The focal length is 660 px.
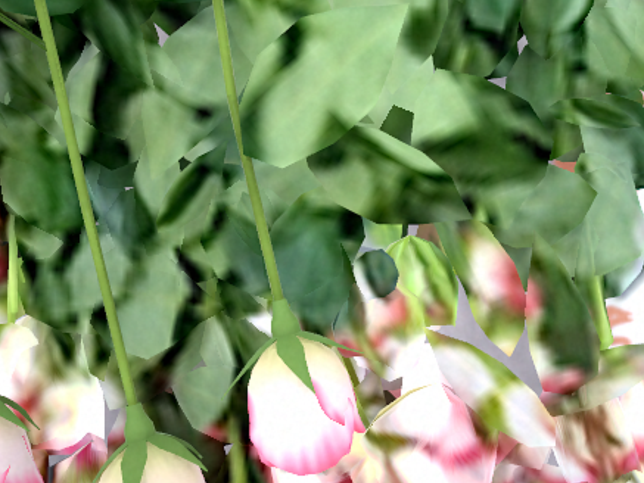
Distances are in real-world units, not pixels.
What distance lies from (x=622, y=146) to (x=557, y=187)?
8.5 cm

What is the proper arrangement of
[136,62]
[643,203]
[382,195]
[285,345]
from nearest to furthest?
[285,345] → [382,195] → [136,62] → [643,203]

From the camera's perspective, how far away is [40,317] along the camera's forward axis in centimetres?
32.7

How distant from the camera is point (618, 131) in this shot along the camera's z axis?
1.246 feet

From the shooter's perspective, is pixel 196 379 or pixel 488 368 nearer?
pixel 488 368

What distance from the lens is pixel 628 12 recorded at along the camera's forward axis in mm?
371

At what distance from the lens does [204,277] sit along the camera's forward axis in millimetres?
314

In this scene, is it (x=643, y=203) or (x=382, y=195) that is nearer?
(x=382, y=195)

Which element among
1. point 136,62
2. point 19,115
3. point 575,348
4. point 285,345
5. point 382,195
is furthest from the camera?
point 575,348

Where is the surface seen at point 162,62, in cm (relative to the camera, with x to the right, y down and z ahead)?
(-6.6, -7.5, 27.7)

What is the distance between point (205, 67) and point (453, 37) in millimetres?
119

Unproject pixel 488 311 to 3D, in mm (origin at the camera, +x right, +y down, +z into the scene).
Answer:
(82, 34, 320)

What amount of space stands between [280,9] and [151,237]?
0.407ft

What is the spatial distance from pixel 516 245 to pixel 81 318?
22.2 centimetres

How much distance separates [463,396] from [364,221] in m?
0.10

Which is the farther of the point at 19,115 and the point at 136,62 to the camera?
the point at 19,115

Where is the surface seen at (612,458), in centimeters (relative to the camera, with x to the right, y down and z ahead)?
(15.1, 11.3, 33.8)

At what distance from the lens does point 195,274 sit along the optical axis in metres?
0.31

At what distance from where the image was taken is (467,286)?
0.31 meters

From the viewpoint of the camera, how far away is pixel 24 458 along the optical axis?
0.24m

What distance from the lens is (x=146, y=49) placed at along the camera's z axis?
0.28 meters

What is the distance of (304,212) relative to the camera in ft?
0.87

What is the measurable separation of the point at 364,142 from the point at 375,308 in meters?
0.08
